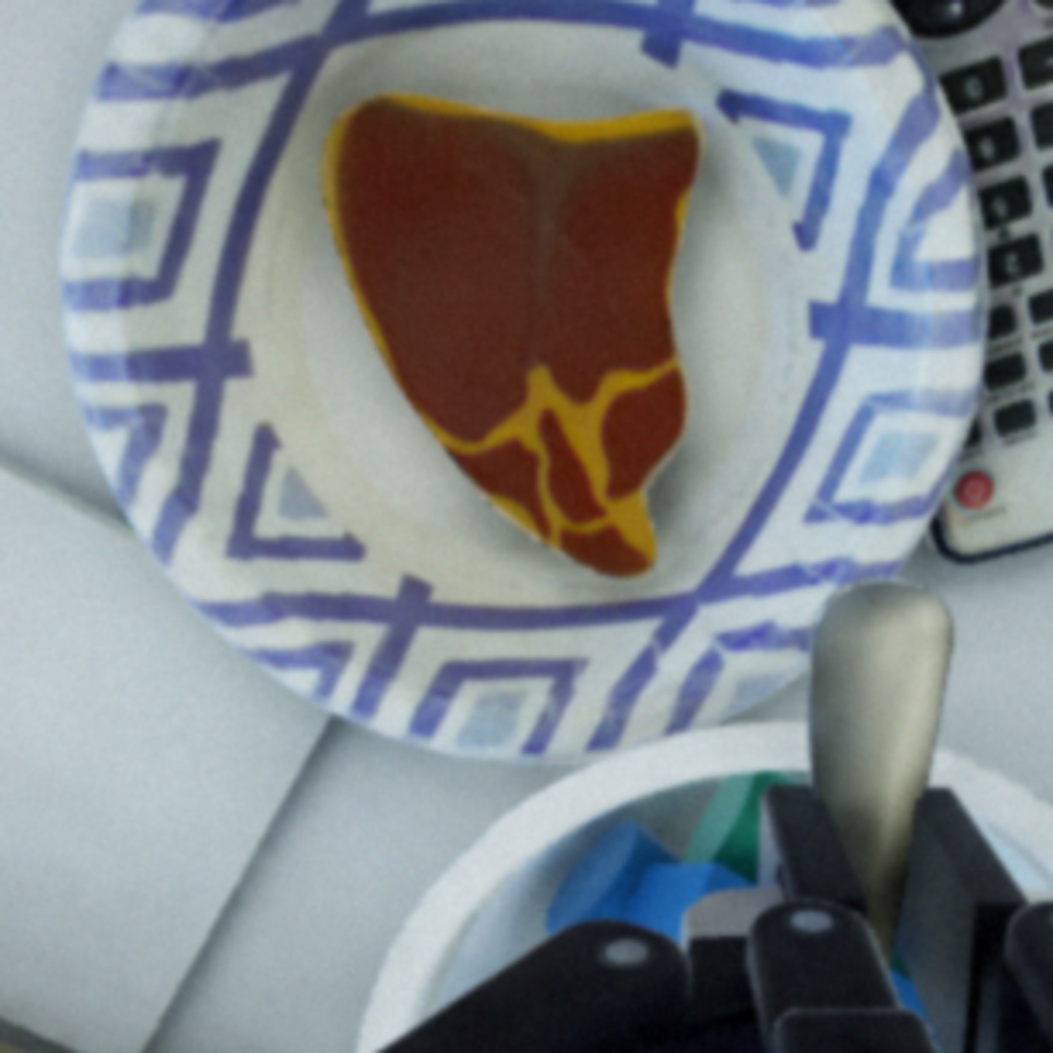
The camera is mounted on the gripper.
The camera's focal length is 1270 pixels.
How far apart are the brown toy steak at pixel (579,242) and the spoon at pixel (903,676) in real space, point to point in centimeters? 11.3
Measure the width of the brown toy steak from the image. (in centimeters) 5.5
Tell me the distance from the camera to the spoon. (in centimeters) 15.4
